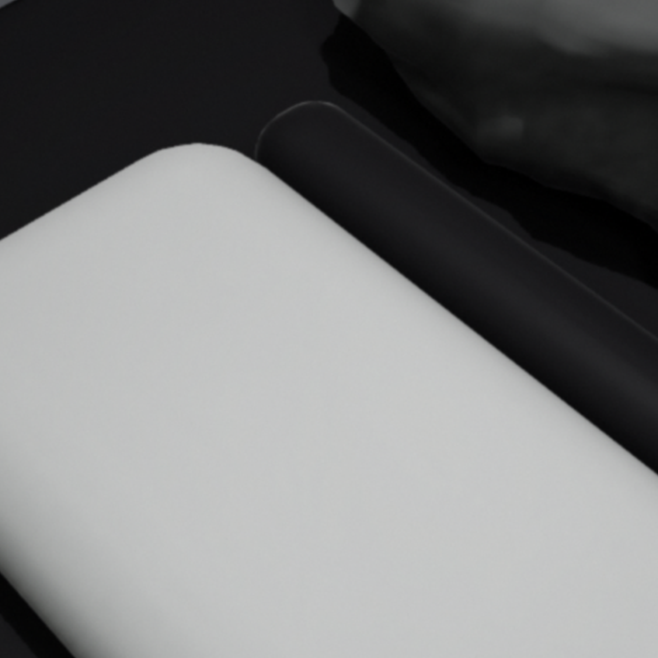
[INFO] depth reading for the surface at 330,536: 25 centimetres
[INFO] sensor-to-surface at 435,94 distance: 37 centimetres
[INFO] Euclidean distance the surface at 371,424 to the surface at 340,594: 3 centimetres
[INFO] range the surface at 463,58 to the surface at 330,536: 13 centimetres
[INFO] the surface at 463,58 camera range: 34 centimetres
